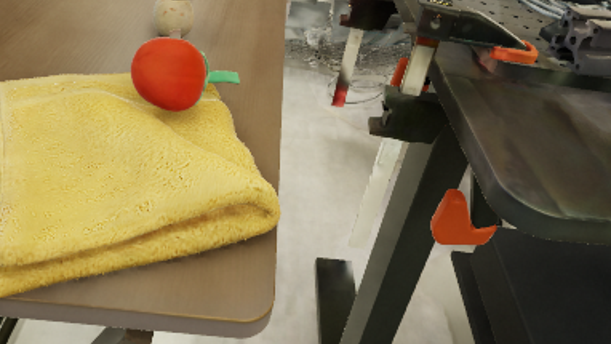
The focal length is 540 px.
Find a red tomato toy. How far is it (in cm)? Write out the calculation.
Position in the image: (168, 60)
Endpoints: (164, 36), (197, 103)
Span in pixels = sqrt((197 - 164)^2 + (103 - 36)^2) = 75 px
Actual span ≈ 5.2 cm
Depth = focal length * actual span / span in pixels = 540 * 5.2 / 75 = 37.4 cm
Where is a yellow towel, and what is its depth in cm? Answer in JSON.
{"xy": [40, 146], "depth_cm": 32.8}
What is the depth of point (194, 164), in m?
0.31
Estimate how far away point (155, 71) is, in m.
0.35
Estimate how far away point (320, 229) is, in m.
1.34
